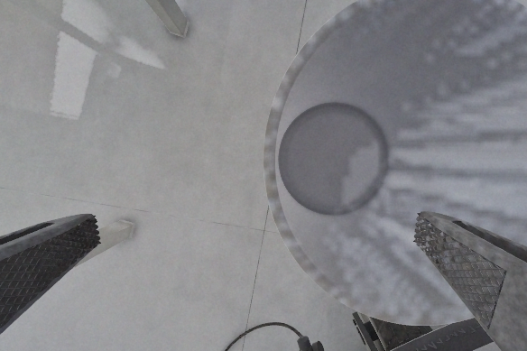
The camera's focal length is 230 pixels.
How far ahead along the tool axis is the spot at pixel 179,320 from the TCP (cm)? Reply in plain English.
Measured along the approach axis, the fingertips are short of the spot at pixel 179,320 by 25.3 centimetres.
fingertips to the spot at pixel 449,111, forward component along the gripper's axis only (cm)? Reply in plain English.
The spot at pixel 449,111 lies ahead of the gripper tips, along the gripper axis, by 20.0 centimetres.
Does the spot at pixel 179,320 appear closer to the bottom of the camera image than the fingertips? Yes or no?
Yes.
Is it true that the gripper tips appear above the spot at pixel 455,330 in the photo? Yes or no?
Yes.
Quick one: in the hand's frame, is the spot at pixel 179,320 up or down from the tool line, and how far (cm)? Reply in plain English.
The up/down offset of the spot at pixel 179,320 from the tool axis, in the tool frame, is 31.7 centimetres down.
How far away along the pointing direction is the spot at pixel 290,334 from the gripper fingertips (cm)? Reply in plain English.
Measured along the approach axis, the fingertips are short of the spot at pixel 290,334 by 25.7 centimetres.
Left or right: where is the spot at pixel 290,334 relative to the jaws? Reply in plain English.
The lateral correction needed for the spot at pixel 290,334 is to the right.
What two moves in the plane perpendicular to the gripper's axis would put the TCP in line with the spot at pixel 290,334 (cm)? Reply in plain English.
To center the spot at pixel 290,334 on the tool axis, the gripper moves 2.1 centimetres to the right and 35.2 centimetres down.
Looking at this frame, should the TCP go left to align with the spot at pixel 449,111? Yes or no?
no
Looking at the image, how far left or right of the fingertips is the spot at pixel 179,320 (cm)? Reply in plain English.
The left-right offset of the spot at pixel 179,320 with respect to the end effector is 16.9 centimetres to the left.
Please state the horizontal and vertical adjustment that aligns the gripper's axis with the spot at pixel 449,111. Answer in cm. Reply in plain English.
To center the spot at pixel 449,111 on the tool axis, the gripper moves 18.7 centimetres to the right and 2.9 centimetres up.
